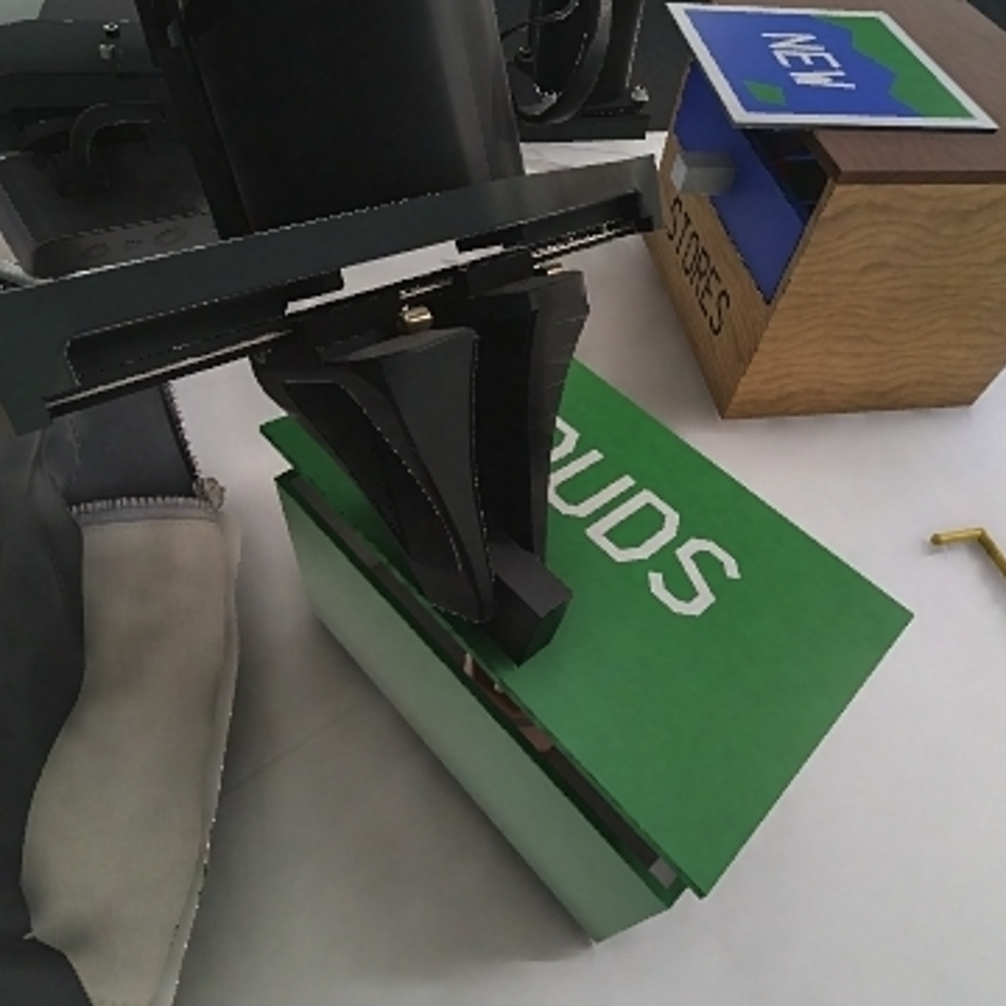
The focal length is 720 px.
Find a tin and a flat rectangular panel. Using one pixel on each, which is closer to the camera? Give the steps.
Tin: at (658, 646), depth ≈ 19.0 cm
Flat rectangular panel: at (814, 71), depth ≈ 31.9 cm
Depths: 19.0 < 31.9
Closer: tin
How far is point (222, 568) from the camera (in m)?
0.291
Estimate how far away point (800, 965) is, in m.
0.242
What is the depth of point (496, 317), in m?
0.151
